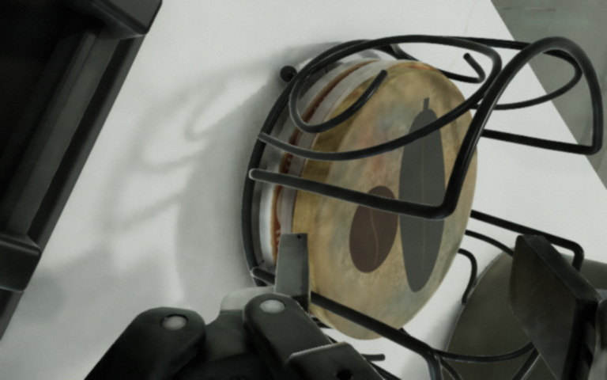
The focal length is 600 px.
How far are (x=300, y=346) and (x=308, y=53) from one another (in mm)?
134

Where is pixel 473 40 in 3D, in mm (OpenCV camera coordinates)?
(53, -46, 186)

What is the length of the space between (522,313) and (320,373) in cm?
8.5

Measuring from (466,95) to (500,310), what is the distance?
0.126 metres

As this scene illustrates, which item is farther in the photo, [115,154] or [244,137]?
[244,137]

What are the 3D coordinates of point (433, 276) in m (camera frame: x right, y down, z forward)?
(0.052, 0.035, 0.239)

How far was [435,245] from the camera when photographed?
235mm

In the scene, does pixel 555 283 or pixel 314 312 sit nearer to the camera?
pixel 555 283

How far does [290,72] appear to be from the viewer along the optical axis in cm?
20.2

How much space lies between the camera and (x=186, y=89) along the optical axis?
0.593 feet

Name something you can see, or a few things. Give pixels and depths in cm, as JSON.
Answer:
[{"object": "wire coaster basket", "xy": [495, 85], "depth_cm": 15.2}]

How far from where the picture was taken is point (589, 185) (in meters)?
0.476

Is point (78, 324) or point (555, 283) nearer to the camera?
point (555, 283)

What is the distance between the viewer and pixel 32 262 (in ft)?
0.405

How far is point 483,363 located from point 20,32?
0.286m

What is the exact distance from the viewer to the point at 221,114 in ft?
0.632

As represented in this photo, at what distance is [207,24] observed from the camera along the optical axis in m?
0.181

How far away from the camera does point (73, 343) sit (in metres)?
0.173
